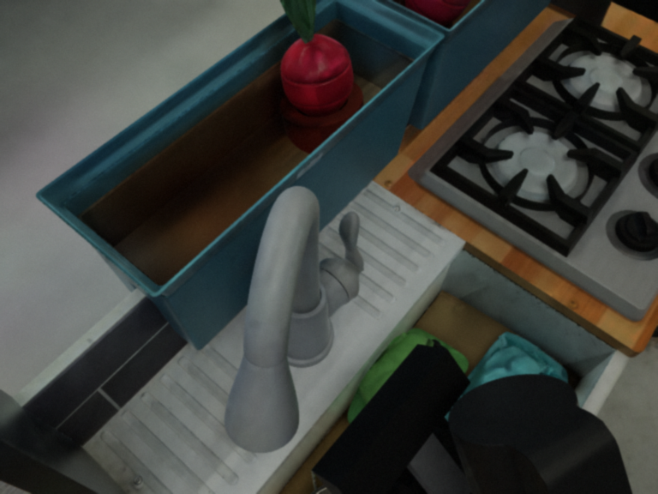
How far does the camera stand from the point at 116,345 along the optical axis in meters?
0.37

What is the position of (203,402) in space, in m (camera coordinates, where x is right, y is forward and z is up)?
(-0.093, 0.426, -0.115)

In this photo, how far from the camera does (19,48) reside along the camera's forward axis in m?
1.44

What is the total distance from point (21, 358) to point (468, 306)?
84.1cm

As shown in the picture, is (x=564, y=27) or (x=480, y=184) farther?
(x=564, y=27)

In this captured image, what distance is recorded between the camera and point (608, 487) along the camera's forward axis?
0.733ft

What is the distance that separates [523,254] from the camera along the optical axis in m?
0.50

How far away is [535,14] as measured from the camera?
578 millimetres

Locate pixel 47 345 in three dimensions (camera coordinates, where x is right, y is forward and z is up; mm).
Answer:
(-511, 1045, -178)

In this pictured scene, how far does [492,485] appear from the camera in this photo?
24.3cm

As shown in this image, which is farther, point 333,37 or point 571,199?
point 571,199

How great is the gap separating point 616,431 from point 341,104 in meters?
0.87

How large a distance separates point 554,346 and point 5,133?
126.6 centimetres

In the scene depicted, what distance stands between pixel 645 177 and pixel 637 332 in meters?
0.15

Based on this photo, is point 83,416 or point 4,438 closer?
point 4,438

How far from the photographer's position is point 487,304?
54.9cm

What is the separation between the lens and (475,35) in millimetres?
462

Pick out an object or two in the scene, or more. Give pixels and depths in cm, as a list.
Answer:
- gray faucet spout (261, 414): 26.8 cm
- red radish (330, 84): 37.7 cm
- gray faucet handle (345, 277): 41.5 cm
- stove knob (636, 225): 48.6 cm
